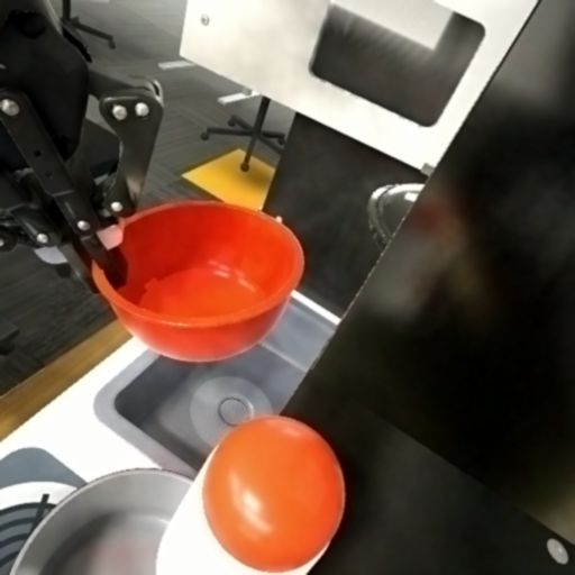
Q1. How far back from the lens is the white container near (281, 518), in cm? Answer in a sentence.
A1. The image puts the white container near (281, 518) at a depth of 7.4cm.

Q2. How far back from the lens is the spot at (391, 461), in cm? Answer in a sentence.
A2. The image puts the spot at (391, 461) at a depth of 15.9cm.

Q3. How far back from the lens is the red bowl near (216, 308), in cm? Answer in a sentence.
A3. The image puts the red bowl near (216, 308) at a depth of 28.7cm.

